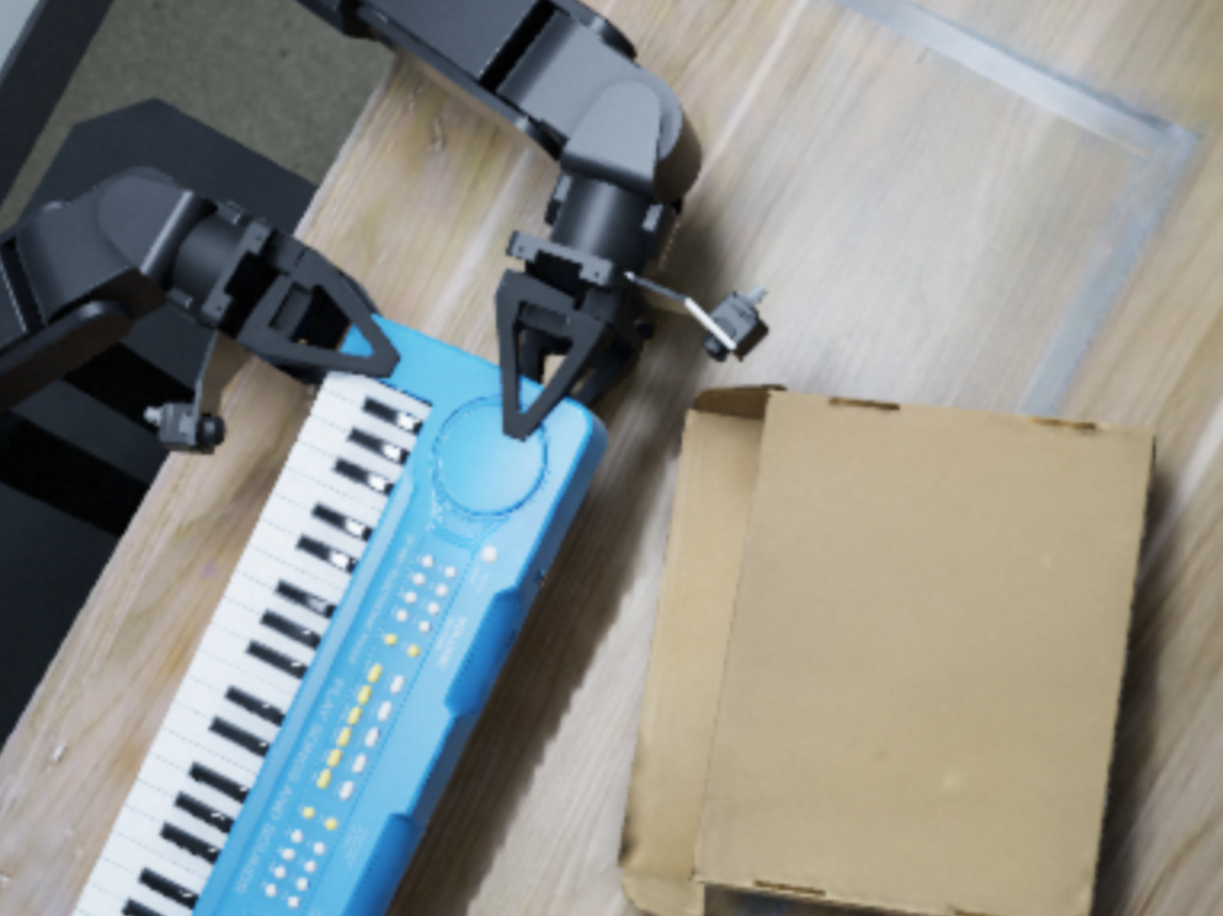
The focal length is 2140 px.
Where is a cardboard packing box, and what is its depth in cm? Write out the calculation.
Pixel: (910, 770)
Endpoints: (851, 909), (922, 403)
Size in pixels = √((922 − 851)² + (909 − 403)²) = 511 px
Physical size ≈ 28.1 cm
Distance from the camera = focal length × physical size / size in pixels = 2140 × 28.1 / 511 = 117.7 cm
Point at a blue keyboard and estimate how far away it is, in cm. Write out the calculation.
Pixel: (411, 520)
Endpoints: (198, 651), (451, 771)
Size in pixels = √((451 − 198)² + (771 − 651)²) = 280 px
Physical size ≈ 16.4 cm
Distance from the camera = focal length × physical size / size in pixels = 2140 × 16.4 / 280 = 125.3 cm
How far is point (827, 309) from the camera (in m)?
1.262
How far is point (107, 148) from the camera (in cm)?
207.1
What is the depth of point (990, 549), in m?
1.164
